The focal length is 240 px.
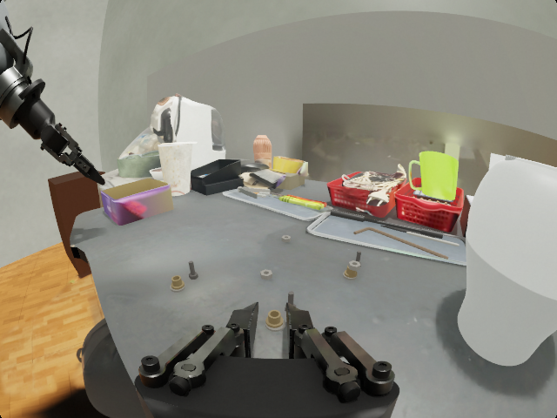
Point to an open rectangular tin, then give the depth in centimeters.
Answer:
(117, 202), 34.7 centimeters

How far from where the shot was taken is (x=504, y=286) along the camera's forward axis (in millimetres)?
92

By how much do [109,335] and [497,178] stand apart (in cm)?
105.4

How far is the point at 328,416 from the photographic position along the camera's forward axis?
0.164 ft

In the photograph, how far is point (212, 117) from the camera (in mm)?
705

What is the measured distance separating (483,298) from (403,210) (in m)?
0.29

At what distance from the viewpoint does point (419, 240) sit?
30.7cm

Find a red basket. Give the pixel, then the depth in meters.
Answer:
(442, 212), 0.328 meters

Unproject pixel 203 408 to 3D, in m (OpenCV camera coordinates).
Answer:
(-0.023, 0.060, 0.052)

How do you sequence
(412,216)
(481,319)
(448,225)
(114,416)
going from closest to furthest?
(481,319) → (448,225) → (412,216) → (114,416)

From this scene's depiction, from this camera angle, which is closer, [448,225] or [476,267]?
[476,267]

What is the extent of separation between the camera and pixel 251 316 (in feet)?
0.43

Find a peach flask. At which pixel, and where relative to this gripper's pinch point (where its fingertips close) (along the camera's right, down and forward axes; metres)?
(262, 149), offset (-0.042, -0.250, 0.509)

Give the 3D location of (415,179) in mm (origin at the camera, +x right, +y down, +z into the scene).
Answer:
(311, -66, 478)

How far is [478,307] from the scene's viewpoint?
0.397ft

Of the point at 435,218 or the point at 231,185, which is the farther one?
the point at 231,185

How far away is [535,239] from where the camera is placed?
2.85 inches

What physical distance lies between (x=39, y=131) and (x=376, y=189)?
1.748 feet

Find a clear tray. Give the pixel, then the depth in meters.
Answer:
[296, 208], 0.446 meters

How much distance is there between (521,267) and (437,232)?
0.25 meters

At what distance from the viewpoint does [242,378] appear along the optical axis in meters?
0.07
